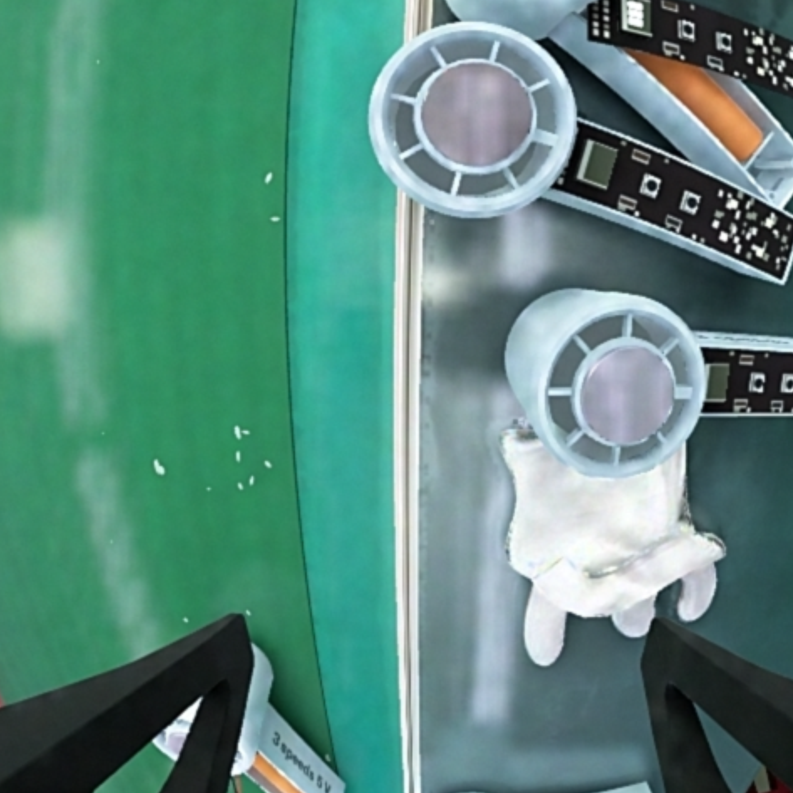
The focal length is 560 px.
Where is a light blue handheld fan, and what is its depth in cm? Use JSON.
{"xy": [631, 359], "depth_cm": 15.2}
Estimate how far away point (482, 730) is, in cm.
29.6
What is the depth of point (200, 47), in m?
0.17
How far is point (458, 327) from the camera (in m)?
0.21
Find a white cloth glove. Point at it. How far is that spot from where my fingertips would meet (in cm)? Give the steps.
Where the fingertips would meet: pixel (447, 646), depth ~ 11.0 cm
White cloth glove: pixel (601, 530), depth ~ 22.8 cm
Ahead = object depth - fingertip depth = 22.8 - 11.0 = 11.8 cm
Right of the fingertips ~ 6.2 cm
Down from the fingertips ~ -0.5 cm
Distance = sqrt(ahead**2 + right**2 + down**2) = sqrt(11.8**2 + 6.2**2 + (-0.5)**2) = 13.3 cm
